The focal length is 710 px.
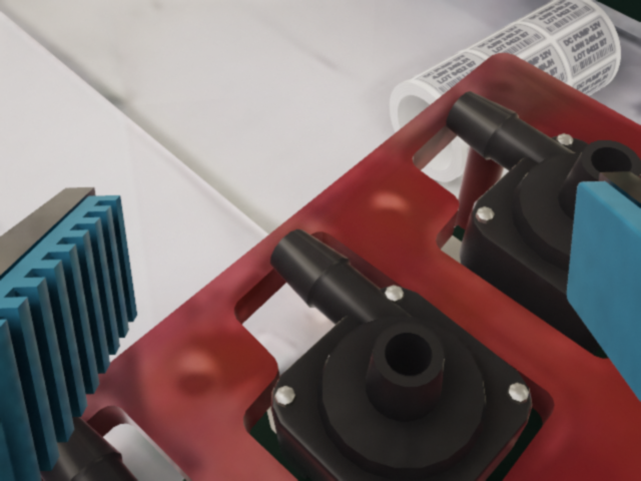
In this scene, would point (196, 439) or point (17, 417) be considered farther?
point (196, 439)

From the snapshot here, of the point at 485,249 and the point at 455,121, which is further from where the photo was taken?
the point at 455,121

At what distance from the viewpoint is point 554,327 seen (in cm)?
15.4

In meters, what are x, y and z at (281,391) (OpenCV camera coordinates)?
(-0.007, 0.028, 0.133)

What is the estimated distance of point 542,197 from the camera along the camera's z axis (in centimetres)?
15.3

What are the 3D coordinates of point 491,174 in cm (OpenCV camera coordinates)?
(5.2, -2.0, 21.6)

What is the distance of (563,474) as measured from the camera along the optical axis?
13.0 centimetres

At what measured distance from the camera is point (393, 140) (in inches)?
7.02

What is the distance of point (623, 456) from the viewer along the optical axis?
0.132 m

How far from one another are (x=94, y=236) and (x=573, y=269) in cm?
5.6

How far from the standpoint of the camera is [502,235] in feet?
0.503

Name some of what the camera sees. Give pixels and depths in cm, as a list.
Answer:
- black pump (441,425): 12.6 cm

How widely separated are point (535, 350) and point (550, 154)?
0.048m

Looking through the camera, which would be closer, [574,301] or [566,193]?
[574,301]

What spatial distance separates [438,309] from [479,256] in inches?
0.83

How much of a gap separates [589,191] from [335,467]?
7.1cm

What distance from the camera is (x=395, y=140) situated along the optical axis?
178mm

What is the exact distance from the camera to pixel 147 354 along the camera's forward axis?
146 millimetres
